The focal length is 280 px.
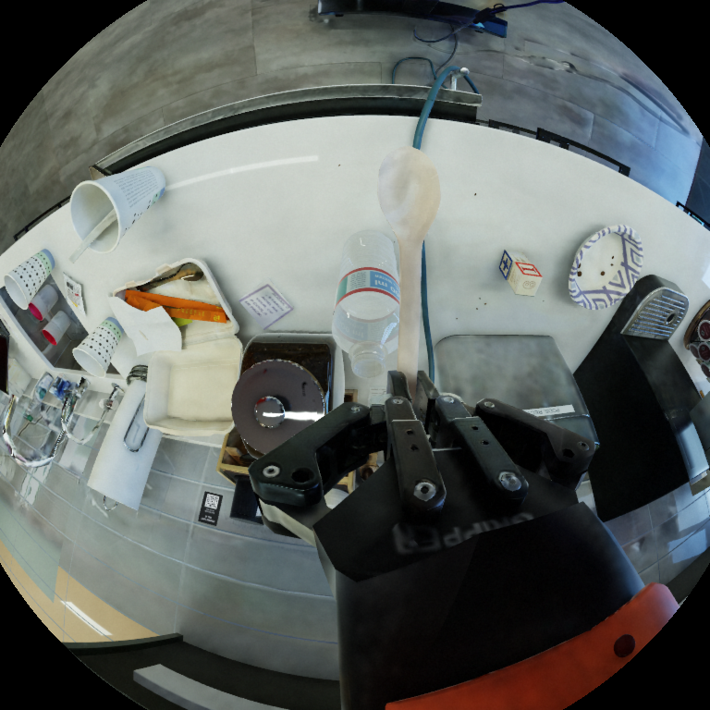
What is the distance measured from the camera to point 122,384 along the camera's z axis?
0.648m

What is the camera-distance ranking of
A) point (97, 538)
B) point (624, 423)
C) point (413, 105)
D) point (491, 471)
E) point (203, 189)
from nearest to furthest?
point (491, 471)
point (413, 105)
point (203, 189)
point (624, 423)
point (97, 538)

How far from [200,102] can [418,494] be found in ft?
4.569

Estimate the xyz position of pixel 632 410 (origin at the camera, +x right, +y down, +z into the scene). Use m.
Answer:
(0.475, 0.096, 0.312)

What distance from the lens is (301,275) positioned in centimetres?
37.5

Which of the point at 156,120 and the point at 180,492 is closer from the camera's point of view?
the point at 180,492

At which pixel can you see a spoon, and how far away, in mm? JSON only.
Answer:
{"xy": [406, 169], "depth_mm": 134}

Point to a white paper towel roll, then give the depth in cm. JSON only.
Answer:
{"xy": [123, 470], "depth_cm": 42.3}

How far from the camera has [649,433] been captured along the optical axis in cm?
26.5

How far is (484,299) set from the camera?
1.262 feet

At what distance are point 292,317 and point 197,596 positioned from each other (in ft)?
2.035

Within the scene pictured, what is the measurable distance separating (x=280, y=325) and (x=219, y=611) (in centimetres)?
60.1

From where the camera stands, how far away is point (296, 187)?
0.924ft

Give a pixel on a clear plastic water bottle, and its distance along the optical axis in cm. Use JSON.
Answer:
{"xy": [358, 309], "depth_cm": 21.8}

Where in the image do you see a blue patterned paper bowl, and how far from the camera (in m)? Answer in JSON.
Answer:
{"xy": [596, 294], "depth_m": 0.329}

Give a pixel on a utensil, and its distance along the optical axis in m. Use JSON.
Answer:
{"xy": [192, 270], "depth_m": 0.355}

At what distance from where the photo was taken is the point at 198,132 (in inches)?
10.18

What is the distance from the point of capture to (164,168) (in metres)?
0.246

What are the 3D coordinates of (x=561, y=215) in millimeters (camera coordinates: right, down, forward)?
(268, -181, 268)

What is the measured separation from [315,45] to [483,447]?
1.248 m

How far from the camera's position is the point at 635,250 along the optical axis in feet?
0.812

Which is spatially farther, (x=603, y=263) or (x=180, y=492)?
(x=180, y=492)
